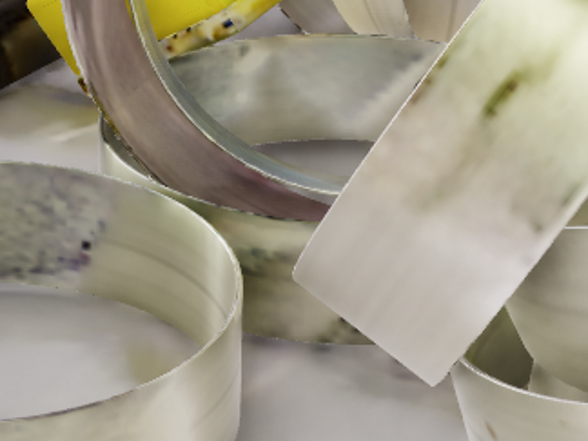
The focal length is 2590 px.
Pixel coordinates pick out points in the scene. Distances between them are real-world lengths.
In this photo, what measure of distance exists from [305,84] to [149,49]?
0.075m

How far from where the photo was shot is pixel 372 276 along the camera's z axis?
16.58 inches

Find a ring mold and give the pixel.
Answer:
(398, 242)

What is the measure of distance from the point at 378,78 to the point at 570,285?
0.962ft

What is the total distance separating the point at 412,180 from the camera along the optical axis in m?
0.405

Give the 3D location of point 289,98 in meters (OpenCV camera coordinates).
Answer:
(-0.001, -0.033, 0.698)

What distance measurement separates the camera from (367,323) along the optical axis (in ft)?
1.433

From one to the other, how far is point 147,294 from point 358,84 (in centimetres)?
11.8

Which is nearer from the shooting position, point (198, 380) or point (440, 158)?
point (440, 158)

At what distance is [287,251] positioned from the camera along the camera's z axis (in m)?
0.588

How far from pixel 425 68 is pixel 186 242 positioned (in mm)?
128

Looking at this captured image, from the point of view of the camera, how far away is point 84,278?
0.616m

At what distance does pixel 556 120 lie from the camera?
395mm

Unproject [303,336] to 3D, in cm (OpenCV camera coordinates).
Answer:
(0.2, 2.7, 59.6)

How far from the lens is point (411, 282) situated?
0.416 m

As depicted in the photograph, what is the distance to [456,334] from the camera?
0.419 metres
